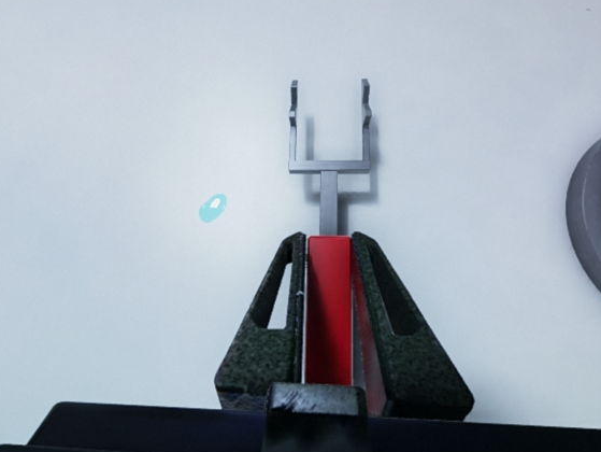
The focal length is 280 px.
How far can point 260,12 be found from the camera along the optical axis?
0.604 ft

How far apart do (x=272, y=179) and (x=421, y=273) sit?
0.303ft

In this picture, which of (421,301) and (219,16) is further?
(219,16)

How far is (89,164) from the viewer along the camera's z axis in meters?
0.167

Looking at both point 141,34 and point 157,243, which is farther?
point 141,34

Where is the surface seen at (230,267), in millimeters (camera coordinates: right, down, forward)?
(-37, 22, 147)

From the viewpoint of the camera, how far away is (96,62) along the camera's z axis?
184mm

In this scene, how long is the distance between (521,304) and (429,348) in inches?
3.94

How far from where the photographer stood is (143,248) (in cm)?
15.3

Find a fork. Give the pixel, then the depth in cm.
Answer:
[330, 288], 10.9 cm

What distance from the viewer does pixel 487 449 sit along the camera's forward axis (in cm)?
4.2

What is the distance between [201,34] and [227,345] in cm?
18.7

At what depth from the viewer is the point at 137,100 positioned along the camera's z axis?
17.5cm

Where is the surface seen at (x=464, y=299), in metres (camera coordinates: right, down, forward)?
(0.080, 0.036, 0.135)

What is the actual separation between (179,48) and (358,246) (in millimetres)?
171

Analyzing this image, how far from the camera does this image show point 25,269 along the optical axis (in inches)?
6.11

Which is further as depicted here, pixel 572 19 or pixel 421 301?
pixel 572 19

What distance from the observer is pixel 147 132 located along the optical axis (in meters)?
0.170
